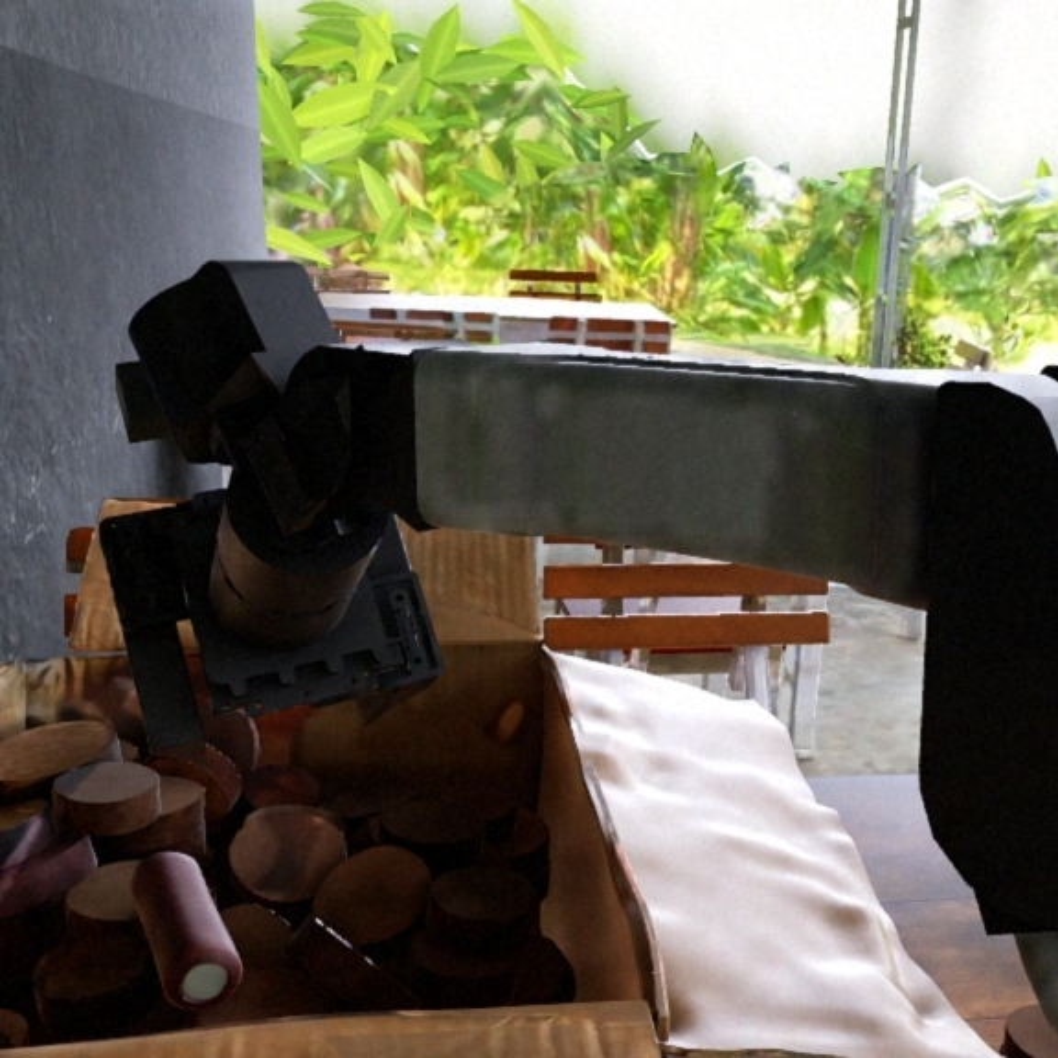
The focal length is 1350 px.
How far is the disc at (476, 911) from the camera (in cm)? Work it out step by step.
Real span ≈ 5.4 cm
Edge pixels: (426, 911), (535, 911)
Apparent span = 535 − 426 = 109 px
Depth = focal length × real span ÷ apparent span = 1350 × 5.4 ÷ 109 = 66.9 cm
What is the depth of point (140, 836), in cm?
72.3
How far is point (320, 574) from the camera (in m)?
0.476
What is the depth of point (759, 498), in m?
0.357
